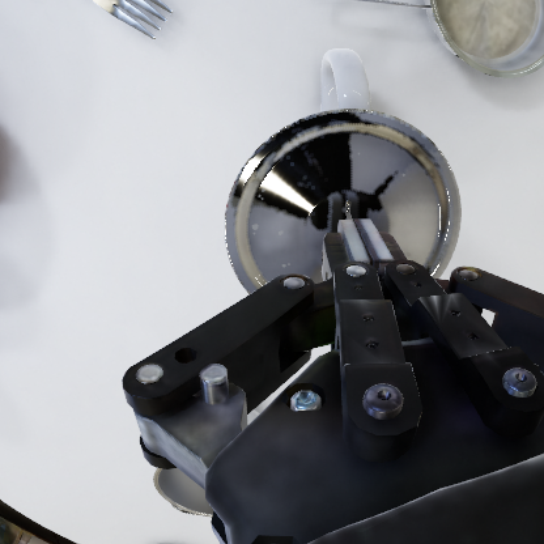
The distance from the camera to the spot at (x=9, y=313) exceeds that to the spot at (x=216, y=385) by 251 mm.
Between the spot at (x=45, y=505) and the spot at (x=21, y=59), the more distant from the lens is the spot at (x=45, y=505).
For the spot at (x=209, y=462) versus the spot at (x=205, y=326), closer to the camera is the spot at (x=209, y=462).
